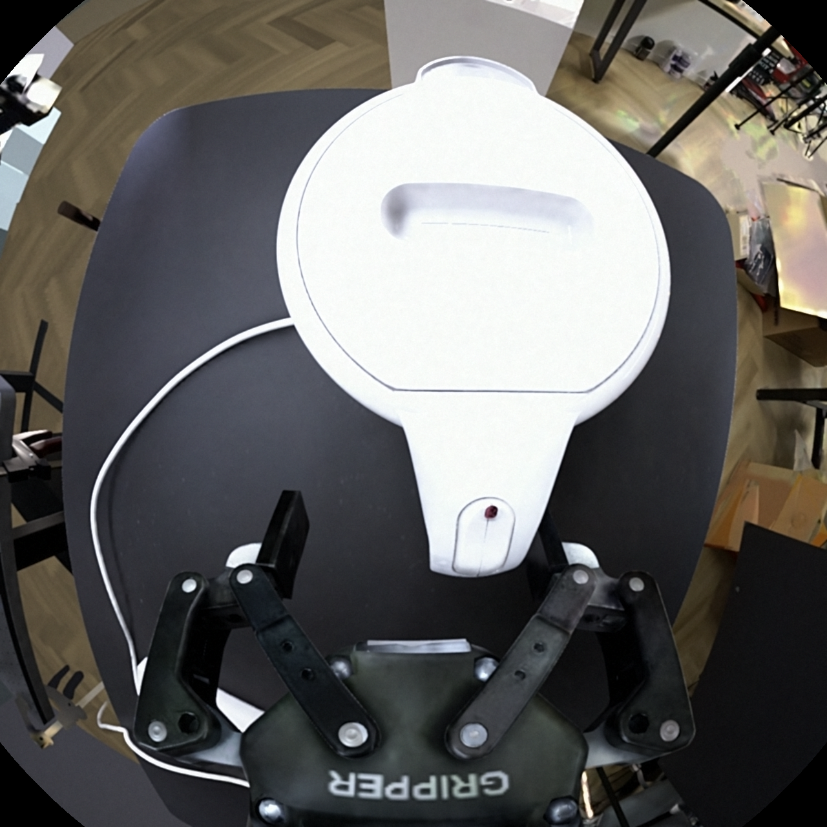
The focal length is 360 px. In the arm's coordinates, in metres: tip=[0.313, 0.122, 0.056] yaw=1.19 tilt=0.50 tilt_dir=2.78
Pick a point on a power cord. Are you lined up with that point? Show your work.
Power cord: pixel (122, 439)
Spot straight below the gripper: (413, 449)
Offset right in the image ≈ -0.267 m
Offset up in the image ≈ 0.002 m
Image right, in the arm's axes = (cos(yaw), sin(yaw)) = (cos(1.19), sin(1.19)) = (0.372, 0.928)
Image up, in the arm's axes = (-sin(yaw), cos(yaw)) = (-0.928, 0.372)
Move = offset right * image right + offset up * image up = -0.267 * (0.372, 0.928) + 0.002 * (-0.928, 0.372) = (-0.101, -0.247) m
New position = tip + move = (0.313, 0.122) + (-0.101, -0.247) = (0.212, -0.125) m
Length of the move = sqrt((-0.101)^2 + (-0.247)^2) = 0.267 m
Lined up (within 0.02 m)? 0.267 >= 0.02, so no
